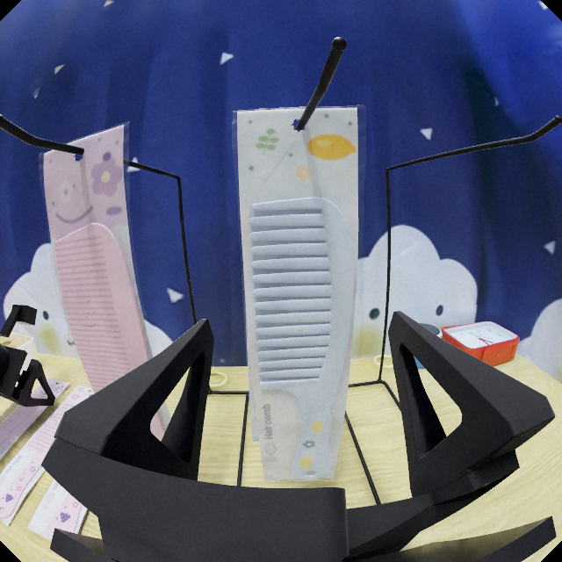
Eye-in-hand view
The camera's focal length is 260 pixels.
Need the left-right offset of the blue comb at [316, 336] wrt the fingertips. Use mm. 10 mm right
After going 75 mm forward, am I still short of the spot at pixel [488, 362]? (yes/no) yes
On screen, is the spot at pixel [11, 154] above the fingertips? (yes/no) yes
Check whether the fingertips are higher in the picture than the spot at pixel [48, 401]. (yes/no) yes
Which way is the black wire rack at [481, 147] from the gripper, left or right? right
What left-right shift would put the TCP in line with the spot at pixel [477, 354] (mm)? 289 mm right
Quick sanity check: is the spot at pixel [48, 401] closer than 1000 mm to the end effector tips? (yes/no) yes
